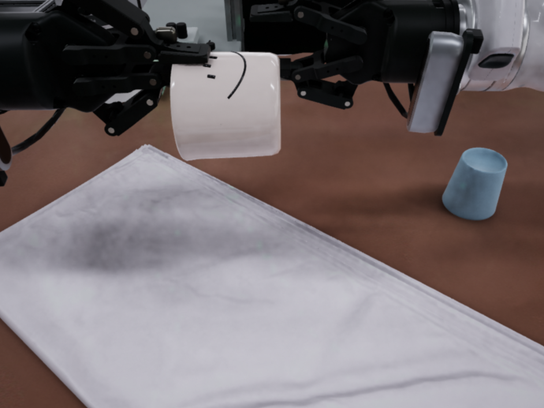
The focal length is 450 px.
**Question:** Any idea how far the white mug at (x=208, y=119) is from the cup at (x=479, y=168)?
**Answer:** 42.4 cm

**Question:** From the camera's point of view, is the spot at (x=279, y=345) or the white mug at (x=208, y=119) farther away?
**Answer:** the spot at (x=279, y=345)

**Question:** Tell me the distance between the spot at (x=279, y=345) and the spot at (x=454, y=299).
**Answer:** 22.4 cm

